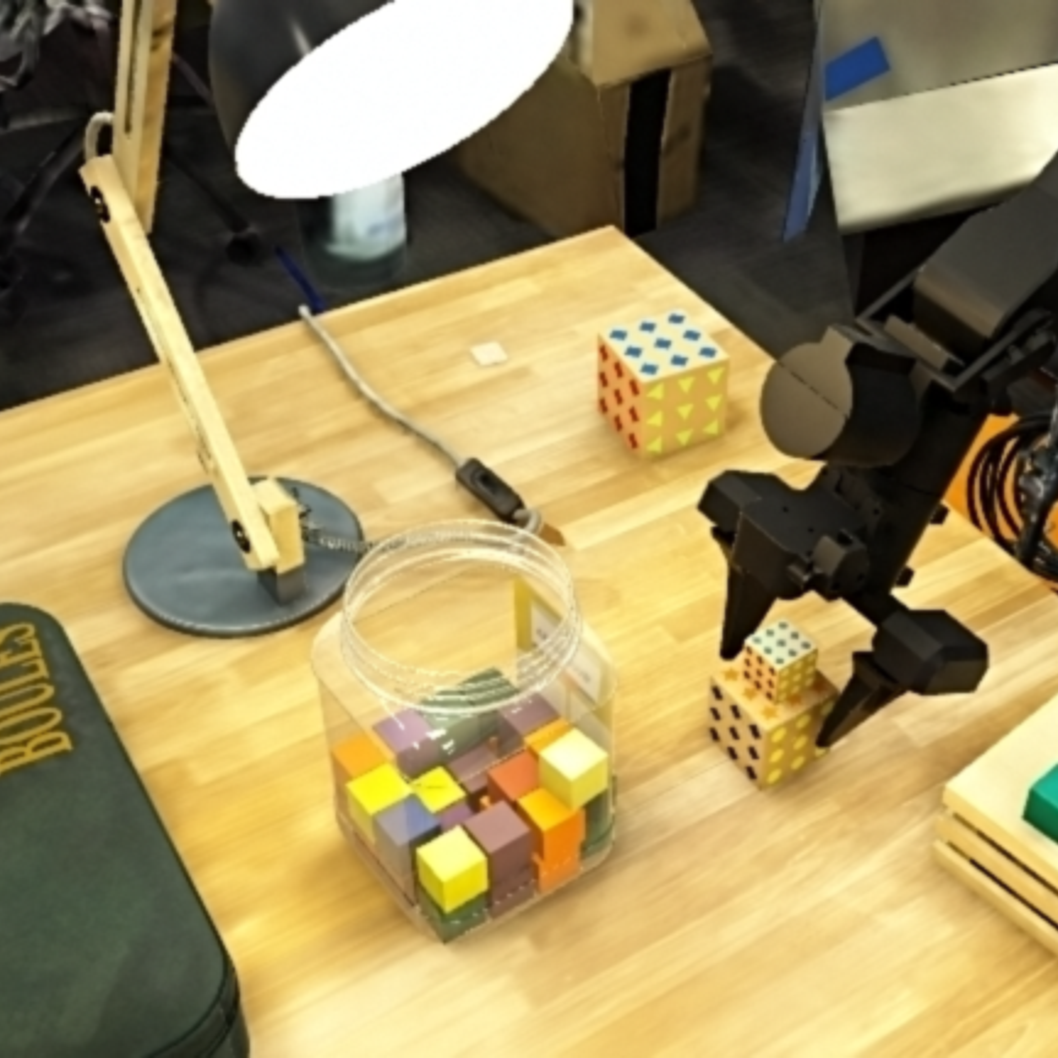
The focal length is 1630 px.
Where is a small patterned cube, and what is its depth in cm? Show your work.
Position in the image: (789, 652)
Edge pixels: (753, 634), (806, 687)
Size in the image = sqrt((806 - 753)^2 + (687 - 634)^2) = 75 px
True size ≈ 4.3 cm
Depth = focal length * true size / size in the image = 1630 * 4.3 / 75 = 93.5 cm
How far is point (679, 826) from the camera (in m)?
0.908
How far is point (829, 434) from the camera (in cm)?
78.6
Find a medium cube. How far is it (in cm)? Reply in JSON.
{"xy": [777, 735], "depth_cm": 90.3}
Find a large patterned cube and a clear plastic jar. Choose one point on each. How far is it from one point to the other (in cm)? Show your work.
Large patterned cube: pixel (664, 375), depth ≈ 111.3 cm
Clear plastic jar: pixel (527, 662), depth ≈ 75.0 cm
Gap in the image plane ≈ 17.3 cm
Depth gap = 111.3 - 75.0 = 36.3 cm
Distance = sqrt(gap in the image plane^2 + depth gap^2) = sqrt(17.3^2 + 36.3^2) = 40.2 cm
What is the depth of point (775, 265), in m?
2.719
